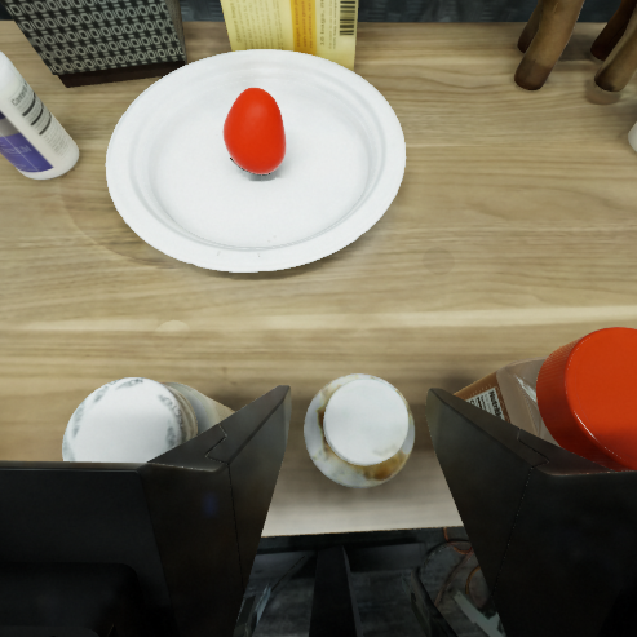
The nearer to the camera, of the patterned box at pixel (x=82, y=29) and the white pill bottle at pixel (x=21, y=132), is the white pill bottle.
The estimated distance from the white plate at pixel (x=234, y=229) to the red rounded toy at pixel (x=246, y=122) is 7 centimetres.
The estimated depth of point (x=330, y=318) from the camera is 22 centimetres.
